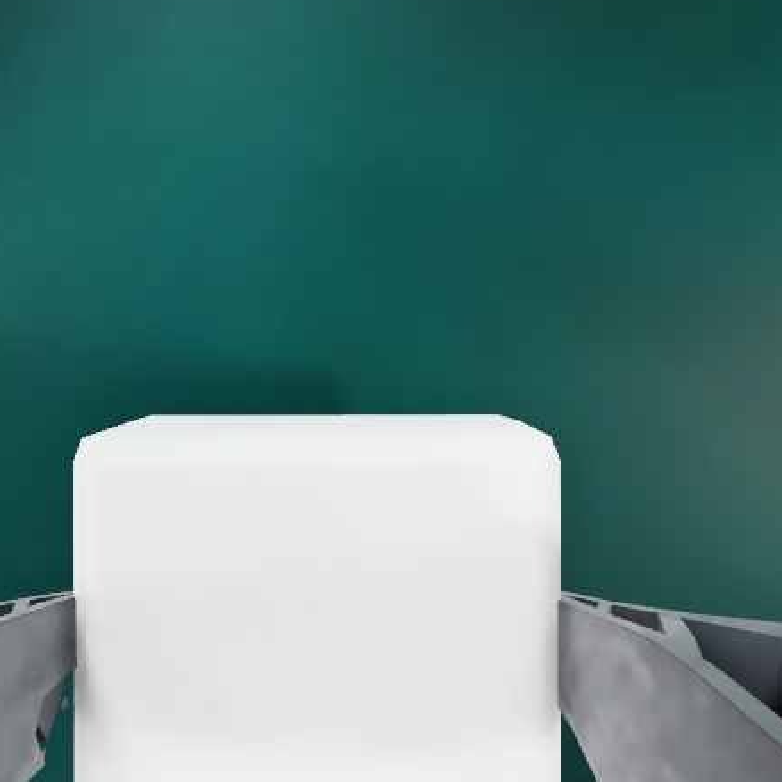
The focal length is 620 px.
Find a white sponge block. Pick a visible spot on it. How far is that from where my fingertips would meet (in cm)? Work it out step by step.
Where the fingertips would meet: pixel (322, 601), depth ≈ 8.8 cm
White sponge block: pixel (232, 697), depth ≈ 7.1 cm
Forward = object depth − fingertip depth = 7.1 − 8.8 = -1.7 cm
Right of the fingertips ≈ -0.9 cm
Down from the fingertips ≈ 0.4 cm
Total distance = √(forward² + right² + down²) = √((-1.7)² + (-0.9)² + 0.4²) = 2.0 cm
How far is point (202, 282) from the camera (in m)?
0.122
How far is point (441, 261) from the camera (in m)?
0.121
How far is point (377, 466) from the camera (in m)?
0.071
